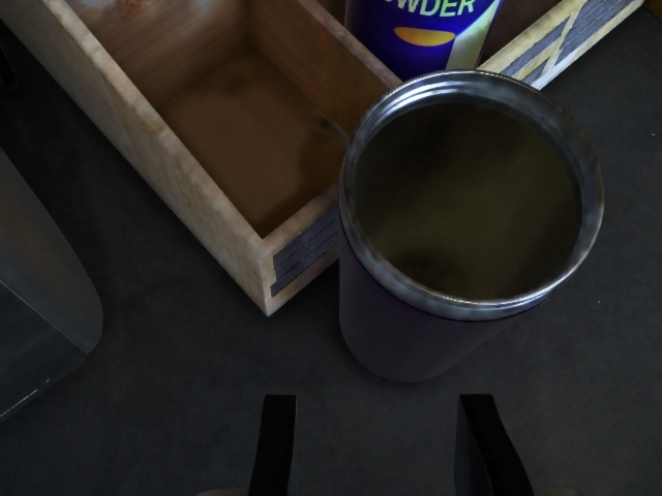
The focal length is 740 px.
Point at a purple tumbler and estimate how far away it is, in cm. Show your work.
Position in the image: (437, 154)
Edge pixels: (339, 284), (575, 121)
Apparent size = √((575 − 339)² + (284 − 121)²) = 287 px
Actual size ≈ 10.1 cm
Distance from the camera = focal length × actual size ÷ apparent size = 740 × 10.1 ÷ 287 = 26.0 cm
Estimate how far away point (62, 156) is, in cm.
40.2
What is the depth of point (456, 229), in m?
0.336
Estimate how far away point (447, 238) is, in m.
0.347
